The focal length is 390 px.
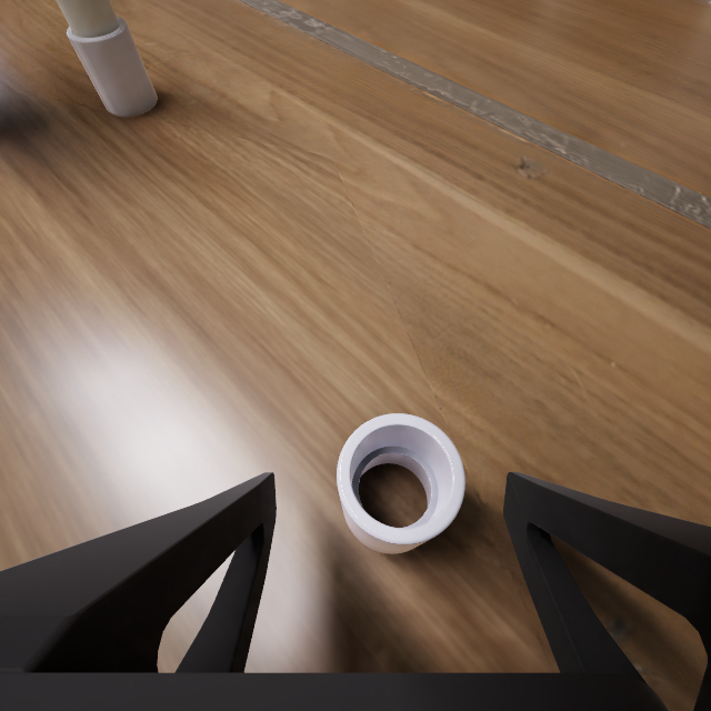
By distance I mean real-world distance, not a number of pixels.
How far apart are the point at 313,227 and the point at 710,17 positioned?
39.0 centimetres

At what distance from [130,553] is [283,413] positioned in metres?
0.10

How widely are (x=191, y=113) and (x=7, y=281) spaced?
0.15m

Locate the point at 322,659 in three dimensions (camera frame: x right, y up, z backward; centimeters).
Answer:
(-1.0, -9.0, -11.7)

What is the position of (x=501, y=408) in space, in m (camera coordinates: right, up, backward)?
(0.057, -0.021, -0.155)

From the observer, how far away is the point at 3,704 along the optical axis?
0.03m

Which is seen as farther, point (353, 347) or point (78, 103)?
point (78, 103)

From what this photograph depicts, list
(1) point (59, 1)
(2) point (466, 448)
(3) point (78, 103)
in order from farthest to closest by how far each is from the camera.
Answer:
(3) point (78, 103) > (1) point (59, 1) > (2) point (466, 448)

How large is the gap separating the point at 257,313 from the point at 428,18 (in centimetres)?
31.3

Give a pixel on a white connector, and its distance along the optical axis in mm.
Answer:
[402, 430], 112 mm

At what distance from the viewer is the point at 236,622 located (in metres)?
0.08

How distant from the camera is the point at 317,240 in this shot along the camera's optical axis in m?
0.20

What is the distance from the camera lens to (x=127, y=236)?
0.20 meters

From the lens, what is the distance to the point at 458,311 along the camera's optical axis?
0.18 metres

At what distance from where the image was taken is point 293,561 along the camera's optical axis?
0.13 m

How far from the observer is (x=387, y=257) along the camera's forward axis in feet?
0.64

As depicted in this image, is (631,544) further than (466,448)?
No

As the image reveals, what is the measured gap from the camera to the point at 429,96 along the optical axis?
0.27 m
